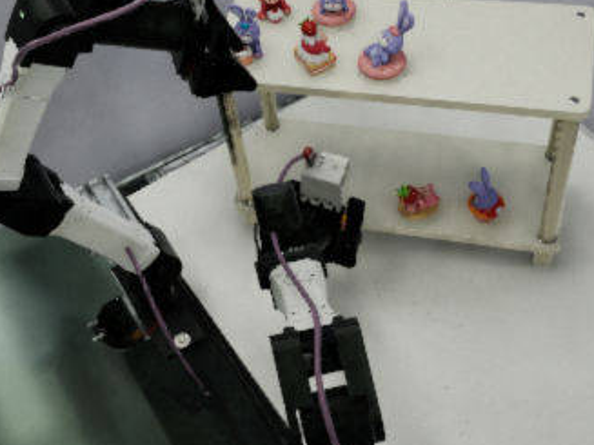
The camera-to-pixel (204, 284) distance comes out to 5 feet.
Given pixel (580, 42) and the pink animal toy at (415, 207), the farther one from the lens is the pink animal toy at (415, 207).
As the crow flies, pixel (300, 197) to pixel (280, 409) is 1 foot.
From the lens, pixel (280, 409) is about 4 feet away.
